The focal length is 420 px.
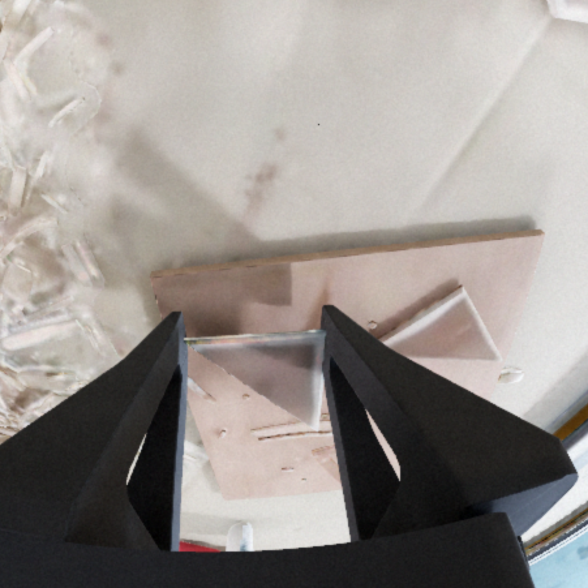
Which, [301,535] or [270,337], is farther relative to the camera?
[301,535]

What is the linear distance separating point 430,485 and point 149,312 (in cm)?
9.9

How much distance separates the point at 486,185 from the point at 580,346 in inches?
4.32

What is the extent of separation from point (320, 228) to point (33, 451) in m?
0.09

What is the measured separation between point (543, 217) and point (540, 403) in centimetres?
11.4

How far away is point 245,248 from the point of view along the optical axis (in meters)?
0.12

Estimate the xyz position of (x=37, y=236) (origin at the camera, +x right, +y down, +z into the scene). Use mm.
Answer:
(-73, -16, 104)

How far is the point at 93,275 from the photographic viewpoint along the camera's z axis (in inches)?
4.51

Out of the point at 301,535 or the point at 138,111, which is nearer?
the point at 138,111

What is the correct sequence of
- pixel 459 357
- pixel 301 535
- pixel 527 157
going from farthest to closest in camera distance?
1. pixel 301 535
2. pixel 459 357
3. pixel 527 157

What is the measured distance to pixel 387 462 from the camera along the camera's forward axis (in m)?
0.10

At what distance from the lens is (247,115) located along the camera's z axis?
94 millimetres

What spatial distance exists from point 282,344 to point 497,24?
0.336 ft

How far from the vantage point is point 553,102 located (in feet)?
0.32

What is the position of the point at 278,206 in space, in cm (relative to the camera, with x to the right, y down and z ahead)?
(-0.4, -2.3, 11.0)

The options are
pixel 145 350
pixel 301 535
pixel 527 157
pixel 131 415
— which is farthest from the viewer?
pixel 301 535

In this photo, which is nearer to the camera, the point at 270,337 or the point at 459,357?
the point at 270,337

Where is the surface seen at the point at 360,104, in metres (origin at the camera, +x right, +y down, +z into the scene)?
(0.017, -0.046, 0.096)

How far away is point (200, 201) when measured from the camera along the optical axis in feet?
0.35

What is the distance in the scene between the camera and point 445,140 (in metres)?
0.10

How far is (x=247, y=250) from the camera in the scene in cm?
11.6

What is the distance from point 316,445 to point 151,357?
110 millimetres

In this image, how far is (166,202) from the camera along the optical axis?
0.10 meters
